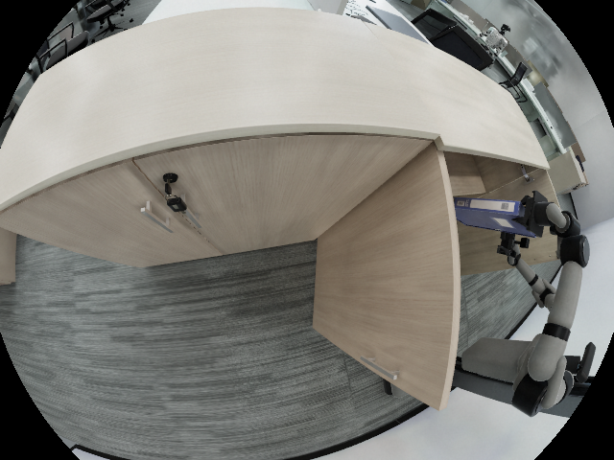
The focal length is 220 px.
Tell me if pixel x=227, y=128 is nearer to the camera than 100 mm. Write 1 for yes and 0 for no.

0

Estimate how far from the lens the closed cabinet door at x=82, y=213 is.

~255 mm

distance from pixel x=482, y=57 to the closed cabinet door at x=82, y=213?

~1761 mm

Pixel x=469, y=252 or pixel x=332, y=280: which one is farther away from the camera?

pixel x=469, y=252

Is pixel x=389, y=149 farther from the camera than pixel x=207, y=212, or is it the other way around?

pixel x=207, y=212

